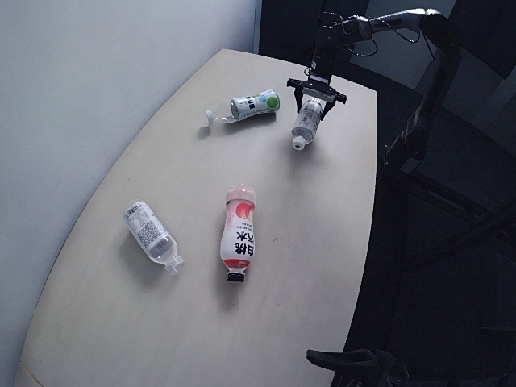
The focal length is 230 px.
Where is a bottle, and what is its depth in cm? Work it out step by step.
Position in the image: (311, 123)
Endpoints: (297, 115), (319, 124)
Size in pixels = sqrt((319 - 297)^2 + (124 - 115)^2) = 24 px
Physical size ≈ 6.3 cm
Depth = focal length * physical size / size in pixels = 230 * 6.3 / 24 = 60.4 cm
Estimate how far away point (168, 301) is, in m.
0.42
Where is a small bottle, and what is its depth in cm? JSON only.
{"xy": [135, 222], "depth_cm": 43.2}
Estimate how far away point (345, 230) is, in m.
0.52
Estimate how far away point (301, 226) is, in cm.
51.9
